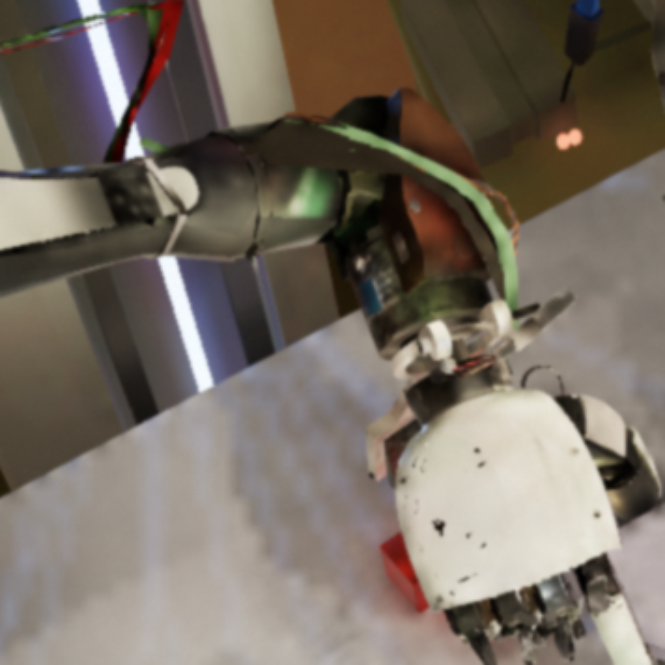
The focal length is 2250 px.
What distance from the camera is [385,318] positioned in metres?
1.01

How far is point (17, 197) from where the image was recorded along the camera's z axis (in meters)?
0.93

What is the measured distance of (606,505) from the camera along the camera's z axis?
99.1cm

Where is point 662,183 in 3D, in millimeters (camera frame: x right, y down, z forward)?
(183, -82, 1245)

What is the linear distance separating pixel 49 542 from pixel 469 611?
0.26 m

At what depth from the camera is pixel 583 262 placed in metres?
1.22

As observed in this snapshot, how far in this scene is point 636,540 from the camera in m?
1.07

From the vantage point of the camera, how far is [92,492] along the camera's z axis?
1.18 m

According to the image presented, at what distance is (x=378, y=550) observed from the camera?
1131 millimetres

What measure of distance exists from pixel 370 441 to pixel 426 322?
111 mm

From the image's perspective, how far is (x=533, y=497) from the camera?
984 millimetres

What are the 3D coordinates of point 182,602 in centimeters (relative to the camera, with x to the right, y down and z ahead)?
(-7.6, 13.6, 112.9)

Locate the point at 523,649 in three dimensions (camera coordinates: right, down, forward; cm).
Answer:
(8.5, 14.1, 99.5)

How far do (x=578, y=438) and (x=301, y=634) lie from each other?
0.20 metres

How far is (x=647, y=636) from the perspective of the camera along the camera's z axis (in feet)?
3.45
